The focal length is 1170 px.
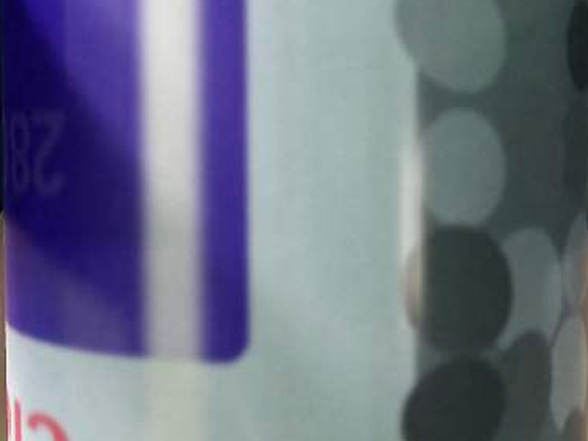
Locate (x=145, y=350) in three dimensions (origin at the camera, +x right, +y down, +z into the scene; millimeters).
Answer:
(-10, 8, 77)

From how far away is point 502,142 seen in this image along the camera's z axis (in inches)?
3.06

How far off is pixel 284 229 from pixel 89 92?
16 millimetres

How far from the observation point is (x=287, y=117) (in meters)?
0.073

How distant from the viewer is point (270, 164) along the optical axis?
2.90 inches

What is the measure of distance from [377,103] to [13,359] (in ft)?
0.114

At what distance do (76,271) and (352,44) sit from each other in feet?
0.079

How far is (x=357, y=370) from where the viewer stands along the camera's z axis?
2.95 inches

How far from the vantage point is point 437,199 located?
2.97 inches

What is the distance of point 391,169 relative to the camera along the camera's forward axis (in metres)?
0.074

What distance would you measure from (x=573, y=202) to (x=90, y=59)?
0.036 m

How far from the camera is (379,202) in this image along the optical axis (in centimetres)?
7.4

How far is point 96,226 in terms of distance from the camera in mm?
78

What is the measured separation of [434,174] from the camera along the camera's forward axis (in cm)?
7.5

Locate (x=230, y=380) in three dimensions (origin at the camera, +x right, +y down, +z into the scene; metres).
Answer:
(-0.004, 0.010, 0.075)

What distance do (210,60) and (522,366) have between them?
1.17 inches

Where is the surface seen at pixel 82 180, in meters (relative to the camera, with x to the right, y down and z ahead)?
(-0.014, -0.003, 0.079)
